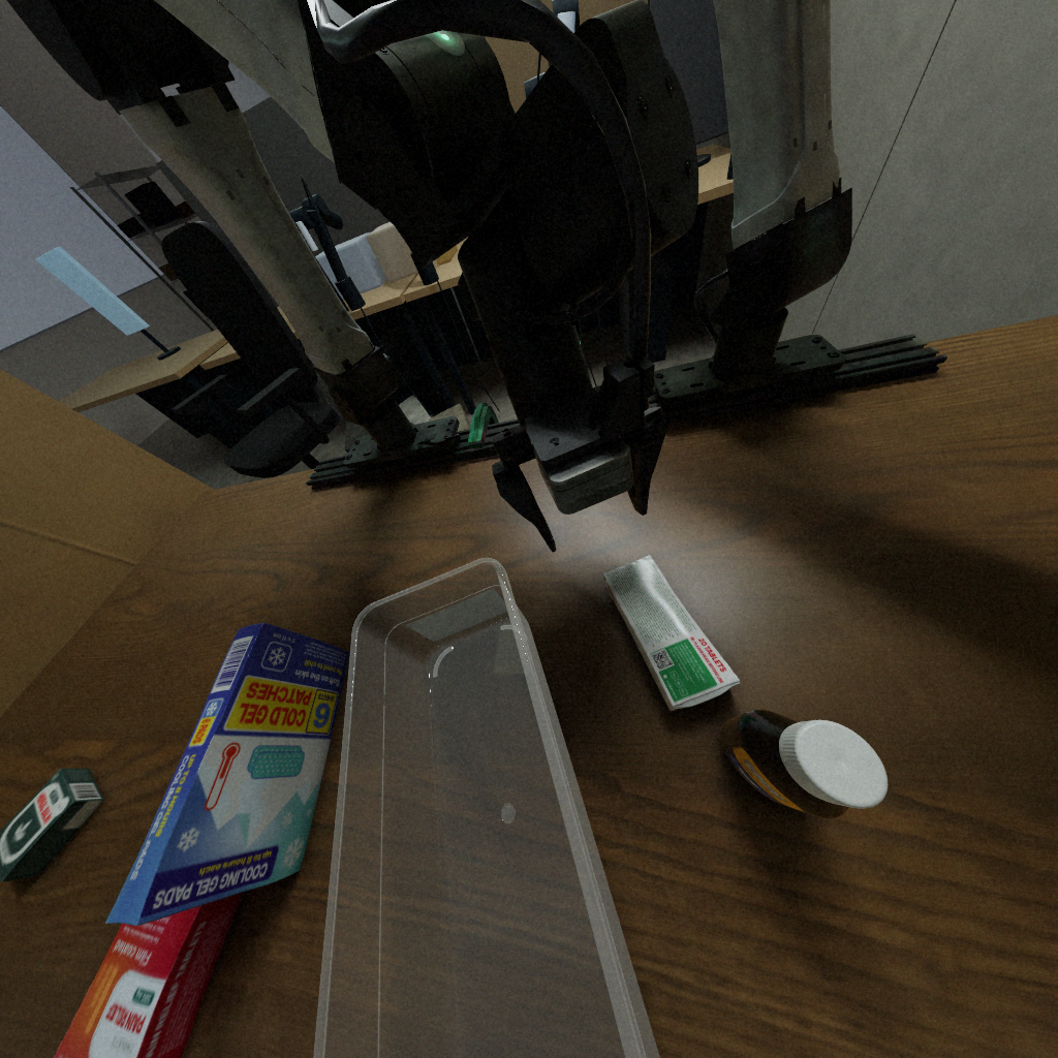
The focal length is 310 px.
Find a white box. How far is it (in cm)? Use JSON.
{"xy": [661, 645], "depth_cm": 24.6}
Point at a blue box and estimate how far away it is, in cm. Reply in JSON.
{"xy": [271, 750], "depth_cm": 25.1}
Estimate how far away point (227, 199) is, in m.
0.248
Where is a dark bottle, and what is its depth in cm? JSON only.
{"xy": [765, 763], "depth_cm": 16.2}
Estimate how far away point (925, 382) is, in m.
0.356
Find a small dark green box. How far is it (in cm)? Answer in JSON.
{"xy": [31, 830], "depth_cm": 30.1}
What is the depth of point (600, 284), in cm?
15.6
